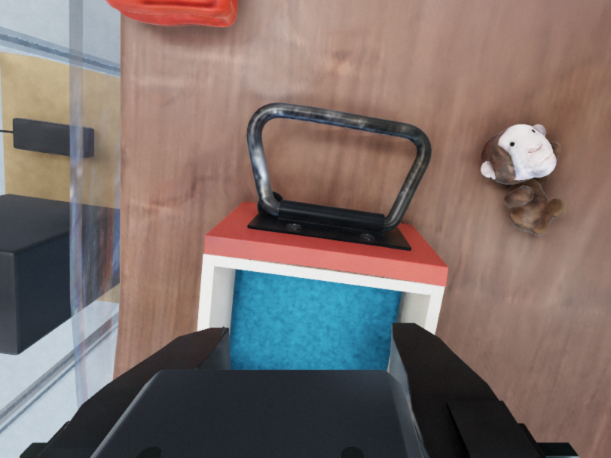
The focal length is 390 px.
Prompt: What translation of the gripper, in its own frame, lands the fingertips on the brown plush monkey at (505, 160)?
[A] 107 millimetres left; 47 millimetres down; 130 millimetres forward
[B] 107 millimetres right; 47 millimetres up; 130 millimetres forward
[C] 107 millimetres left; 47 millimetres up; 130 millimetres forward
[D] 107 millimetres right; 47 millimetres down; 130 millimetres forward
Response: B

Prompt: What is the two-direction offset between the gripper axis and the spot at pixel (554, 60)?
[A] 144 millimetres right; 107 millimetres up
[B] 144 millimetres left; 107 millimetres down
[C] 144 millimetres right; 107 millimetres down
[D] 144 millimetres left; 107 millimetres up
Response: A

Prompt: Please identify which of the red drawer at (319, 245) and the spot at pixel (536, 245) is closest to the gripper fingertips.
[A] the spot at pixel (536, 245)
[B] the red drawer at (319, 245)
Response: B

Prompt: What is the projected distance from the fingertips to the spot at pixel (554, 60) along the approach direction?
[A] 157 millimetres
[B] 112 millimetres
Response: A

